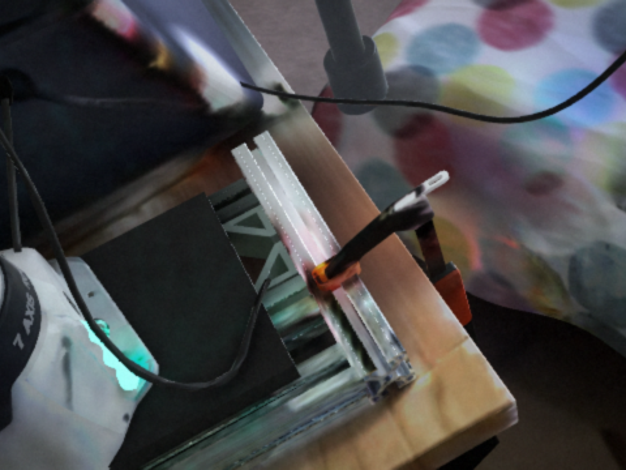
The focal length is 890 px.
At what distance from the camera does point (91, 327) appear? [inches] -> 22.0
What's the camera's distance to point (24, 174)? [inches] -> 22.4
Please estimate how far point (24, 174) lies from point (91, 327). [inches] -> 4.2
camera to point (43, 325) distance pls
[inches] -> 21.7
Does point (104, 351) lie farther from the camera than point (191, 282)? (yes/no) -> no
